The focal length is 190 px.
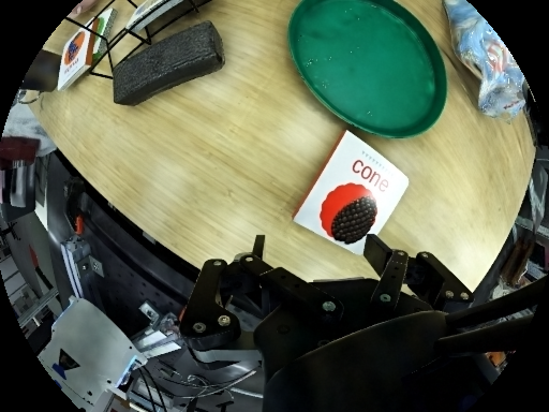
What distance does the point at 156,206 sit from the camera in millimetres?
197

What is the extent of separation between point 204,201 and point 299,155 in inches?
4.23

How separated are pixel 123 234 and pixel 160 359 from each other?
0.329 m

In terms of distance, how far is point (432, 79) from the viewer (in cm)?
14.0

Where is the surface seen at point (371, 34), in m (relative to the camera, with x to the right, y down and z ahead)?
(0.104, -0.184, 0.132)

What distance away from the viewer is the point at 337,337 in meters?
0.056

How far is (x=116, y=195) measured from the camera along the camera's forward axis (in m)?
0.195

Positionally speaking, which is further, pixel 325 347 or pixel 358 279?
pixel 358 279

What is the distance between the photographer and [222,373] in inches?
12.26

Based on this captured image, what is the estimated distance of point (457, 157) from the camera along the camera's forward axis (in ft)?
0.553

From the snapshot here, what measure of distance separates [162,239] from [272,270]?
0.181m

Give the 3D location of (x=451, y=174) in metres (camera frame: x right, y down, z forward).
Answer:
(0.231, -0.041, 0.175)

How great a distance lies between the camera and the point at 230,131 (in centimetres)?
17.4

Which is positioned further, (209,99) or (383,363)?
(209,99)

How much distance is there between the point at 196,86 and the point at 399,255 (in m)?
0.228

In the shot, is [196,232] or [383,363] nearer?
[383,363]

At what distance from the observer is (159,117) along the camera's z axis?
169 millimetres
